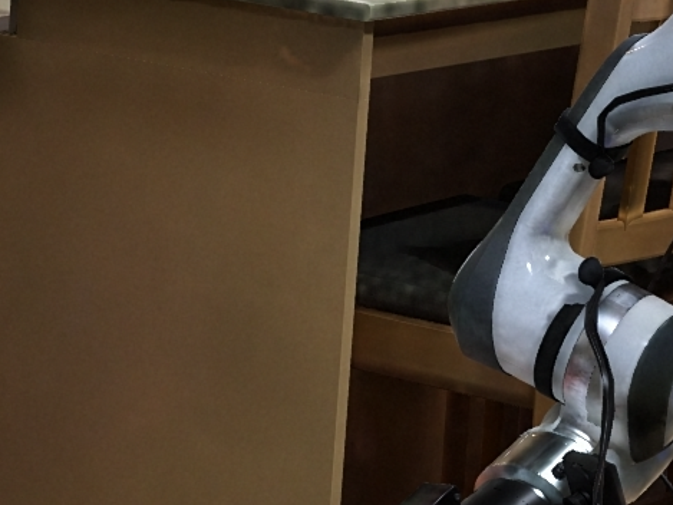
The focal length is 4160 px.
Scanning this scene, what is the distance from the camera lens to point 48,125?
461.6cm

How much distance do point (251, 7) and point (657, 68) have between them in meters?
1.642

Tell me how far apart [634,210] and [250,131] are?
1.379 feet

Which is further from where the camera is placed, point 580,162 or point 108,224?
point 108,224

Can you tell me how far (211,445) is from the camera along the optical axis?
178.96 inches

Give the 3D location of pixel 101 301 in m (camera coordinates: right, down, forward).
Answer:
(-0.261, 0.055, 4.607)

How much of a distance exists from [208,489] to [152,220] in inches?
11.88

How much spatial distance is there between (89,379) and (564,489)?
182.3cm

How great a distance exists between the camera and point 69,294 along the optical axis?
4632mm

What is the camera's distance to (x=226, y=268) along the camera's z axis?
14.770ft

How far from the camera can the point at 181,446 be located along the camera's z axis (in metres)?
4.570

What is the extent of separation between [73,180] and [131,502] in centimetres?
36.4

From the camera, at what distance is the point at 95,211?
4.594 meters

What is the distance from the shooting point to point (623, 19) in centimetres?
433.6

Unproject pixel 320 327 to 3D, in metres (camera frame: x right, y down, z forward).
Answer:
(-0.017, 0.080, 4.441)

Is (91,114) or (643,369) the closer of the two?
(643,369)

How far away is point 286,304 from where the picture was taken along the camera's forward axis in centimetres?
446.2

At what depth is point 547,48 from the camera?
15.384 ft

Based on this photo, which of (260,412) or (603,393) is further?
(260,412)

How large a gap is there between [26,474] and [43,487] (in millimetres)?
27

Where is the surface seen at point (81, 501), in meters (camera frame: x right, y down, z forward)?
(-0.286, 0.279, 4.662)
